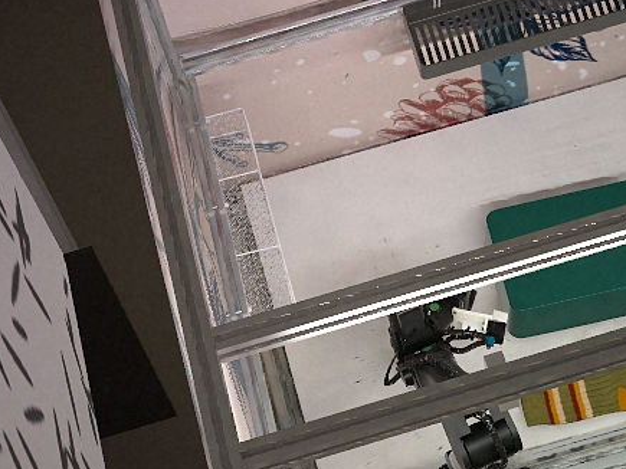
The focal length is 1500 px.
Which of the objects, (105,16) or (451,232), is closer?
(105,16)

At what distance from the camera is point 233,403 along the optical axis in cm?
201.0

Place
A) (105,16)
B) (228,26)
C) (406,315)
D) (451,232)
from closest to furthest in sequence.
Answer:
(105,16), (406,315), (228,26), (451,232)

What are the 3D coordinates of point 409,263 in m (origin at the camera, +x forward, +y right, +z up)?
(2.776, 0.178, -0.055)

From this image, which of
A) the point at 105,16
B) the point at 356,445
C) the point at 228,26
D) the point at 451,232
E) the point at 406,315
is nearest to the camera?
the point at 356,445

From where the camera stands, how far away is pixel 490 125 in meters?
2.921

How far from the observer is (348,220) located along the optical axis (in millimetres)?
2848

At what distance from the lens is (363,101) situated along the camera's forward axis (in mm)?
2847

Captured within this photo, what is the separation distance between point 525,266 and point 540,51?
4.374 feet

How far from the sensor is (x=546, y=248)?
62.34 inches

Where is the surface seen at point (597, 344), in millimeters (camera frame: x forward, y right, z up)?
(1514, 289, -112)

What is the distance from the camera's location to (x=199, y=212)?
2.642 m

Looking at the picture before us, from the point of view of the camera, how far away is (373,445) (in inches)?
101.86

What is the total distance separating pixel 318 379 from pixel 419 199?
417 millimetres

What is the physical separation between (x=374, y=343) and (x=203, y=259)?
0.392m

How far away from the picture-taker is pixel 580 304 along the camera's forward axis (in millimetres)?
2600

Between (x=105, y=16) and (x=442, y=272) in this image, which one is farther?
(x=105, y=16)

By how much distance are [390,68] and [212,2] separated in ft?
1.318

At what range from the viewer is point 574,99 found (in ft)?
9.596

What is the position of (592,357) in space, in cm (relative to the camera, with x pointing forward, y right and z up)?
(150.6, 28.2, -12.4)

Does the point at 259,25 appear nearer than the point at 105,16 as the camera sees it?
No

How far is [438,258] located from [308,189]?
0.302 metres

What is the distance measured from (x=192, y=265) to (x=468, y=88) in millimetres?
1361
